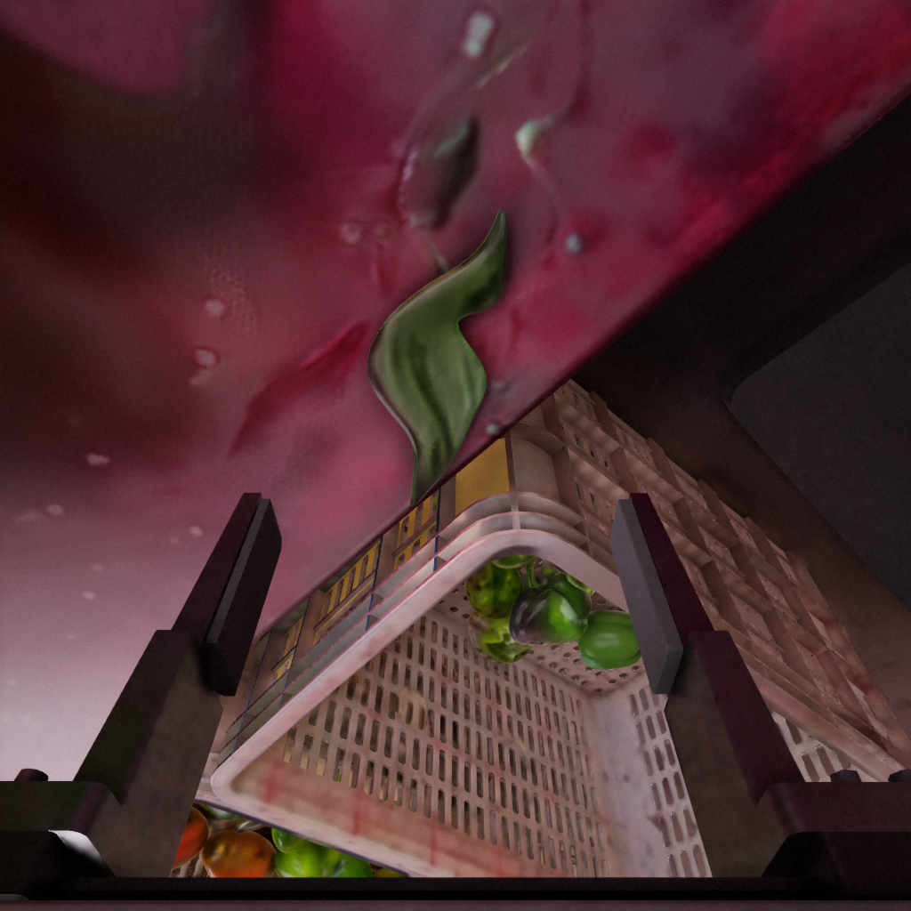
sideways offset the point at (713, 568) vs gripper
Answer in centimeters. Right by 19.5 centimeters
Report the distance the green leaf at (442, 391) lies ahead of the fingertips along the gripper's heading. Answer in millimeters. 47 millimeters
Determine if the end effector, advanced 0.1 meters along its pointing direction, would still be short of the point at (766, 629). Yes
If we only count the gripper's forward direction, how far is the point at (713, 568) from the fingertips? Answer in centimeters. 22.2 centimeters
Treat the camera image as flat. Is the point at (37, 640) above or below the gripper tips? Below
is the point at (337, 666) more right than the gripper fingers No
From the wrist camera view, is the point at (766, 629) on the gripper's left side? No
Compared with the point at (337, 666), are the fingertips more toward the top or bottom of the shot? Top
